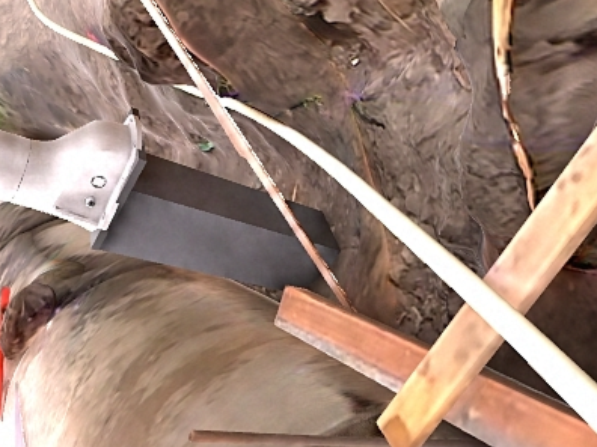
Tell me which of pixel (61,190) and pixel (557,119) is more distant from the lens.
Of pixel (61,190) and pixel (557,119), the one sitting further away is pixel (61,190).
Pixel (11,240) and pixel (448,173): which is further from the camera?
From the camera's viewpoint, the farther of pixel (11,240) and pixel (448,173) is pixel (11,240).
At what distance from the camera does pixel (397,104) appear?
Measured from the camera, pixel (397,104) is 115.2 cm away.
